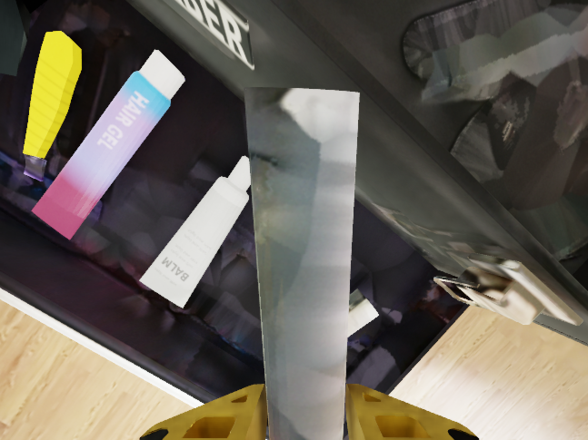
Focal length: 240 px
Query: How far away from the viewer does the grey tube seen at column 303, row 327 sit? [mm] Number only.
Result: 73
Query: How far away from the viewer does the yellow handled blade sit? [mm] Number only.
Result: 180
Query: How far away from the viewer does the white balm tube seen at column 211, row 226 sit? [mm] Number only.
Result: 191
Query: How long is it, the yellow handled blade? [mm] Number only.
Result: 106
